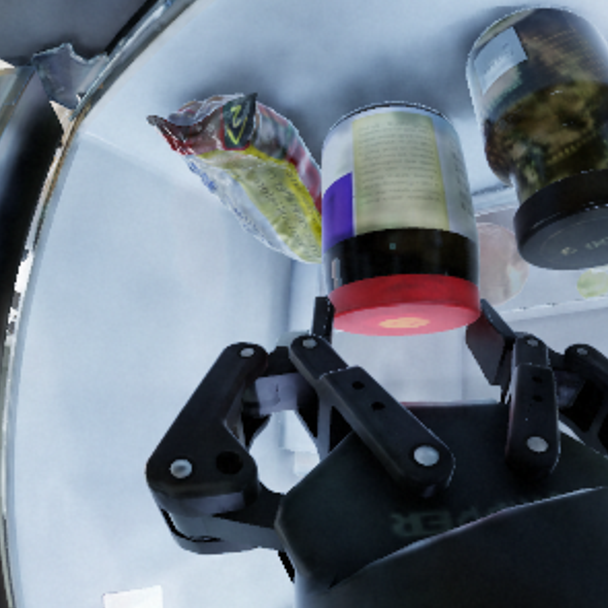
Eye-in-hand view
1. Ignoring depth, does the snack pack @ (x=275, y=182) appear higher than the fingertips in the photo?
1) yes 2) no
1) yes
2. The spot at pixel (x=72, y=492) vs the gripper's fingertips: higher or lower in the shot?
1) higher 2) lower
2) lower
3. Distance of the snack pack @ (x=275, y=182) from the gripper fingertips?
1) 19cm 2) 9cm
2) 9cm
